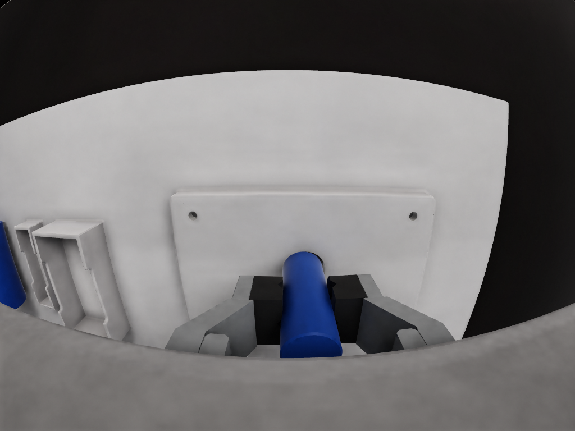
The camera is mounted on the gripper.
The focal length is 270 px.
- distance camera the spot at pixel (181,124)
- Roughly 10.2cm
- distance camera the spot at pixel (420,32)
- Roughly 9.5cm
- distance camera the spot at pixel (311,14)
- Roughly 9.4cm
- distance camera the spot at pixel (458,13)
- Roughly 9.0cm
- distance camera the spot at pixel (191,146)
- Roughly 10.5cm
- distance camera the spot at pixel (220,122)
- Roughly 10.2cm
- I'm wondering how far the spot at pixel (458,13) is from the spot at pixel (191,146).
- Roughly 14.5cm
